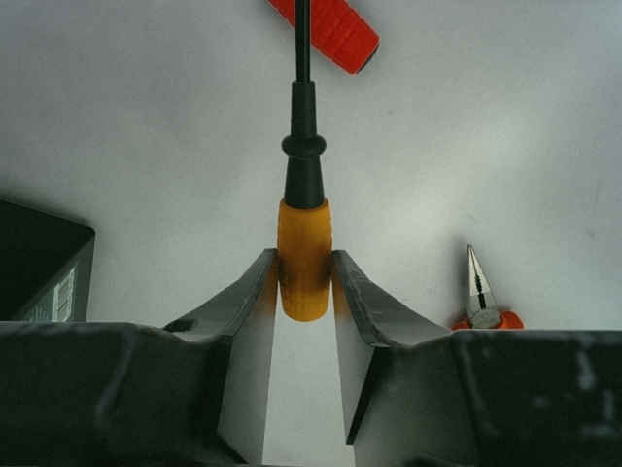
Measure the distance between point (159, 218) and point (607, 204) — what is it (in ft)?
0.927

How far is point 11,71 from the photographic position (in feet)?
0.619

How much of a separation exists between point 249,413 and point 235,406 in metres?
0.019

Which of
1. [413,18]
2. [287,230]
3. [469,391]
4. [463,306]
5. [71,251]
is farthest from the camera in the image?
[463,306]

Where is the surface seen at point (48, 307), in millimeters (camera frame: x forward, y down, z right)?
(195, 40, -141)

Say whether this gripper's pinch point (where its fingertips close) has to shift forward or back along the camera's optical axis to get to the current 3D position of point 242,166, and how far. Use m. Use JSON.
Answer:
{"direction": "forward", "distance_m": 0.069}

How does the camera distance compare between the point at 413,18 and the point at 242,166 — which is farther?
the point at 242,166

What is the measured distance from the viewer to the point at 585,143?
208 millimetres

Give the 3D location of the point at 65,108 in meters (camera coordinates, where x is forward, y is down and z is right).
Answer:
(0.198, -0.068, -0.134)

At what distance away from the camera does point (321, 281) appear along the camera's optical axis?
0.476 ft

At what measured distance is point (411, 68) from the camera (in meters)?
0.189

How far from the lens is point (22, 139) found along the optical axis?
0.206 m

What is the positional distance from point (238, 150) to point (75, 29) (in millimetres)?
96

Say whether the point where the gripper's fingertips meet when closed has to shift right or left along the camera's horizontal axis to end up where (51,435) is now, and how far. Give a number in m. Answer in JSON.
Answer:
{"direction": "left", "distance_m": 0.019}

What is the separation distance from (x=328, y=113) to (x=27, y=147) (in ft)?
0.569

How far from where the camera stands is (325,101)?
0.196m

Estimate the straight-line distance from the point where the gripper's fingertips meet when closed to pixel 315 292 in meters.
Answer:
0.020

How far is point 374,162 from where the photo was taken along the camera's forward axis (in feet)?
0.700

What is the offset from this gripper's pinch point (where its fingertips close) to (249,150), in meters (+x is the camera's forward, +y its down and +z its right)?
(0.065, -0.052, -0.033)

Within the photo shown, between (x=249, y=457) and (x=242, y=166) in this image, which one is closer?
(x=249, y=457)

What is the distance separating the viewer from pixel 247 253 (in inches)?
9.61

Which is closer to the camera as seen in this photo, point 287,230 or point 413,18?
point 287,230

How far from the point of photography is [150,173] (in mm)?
216

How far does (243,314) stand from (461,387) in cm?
5.7

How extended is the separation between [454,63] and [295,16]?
0.116m

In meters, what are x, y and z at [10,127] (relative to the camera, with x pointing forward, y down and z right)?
(0.203, -0.059, -0.168)

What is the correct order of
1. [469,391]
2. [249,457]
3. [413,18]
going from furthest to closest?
[413,18] > [249,457] > [469,391]
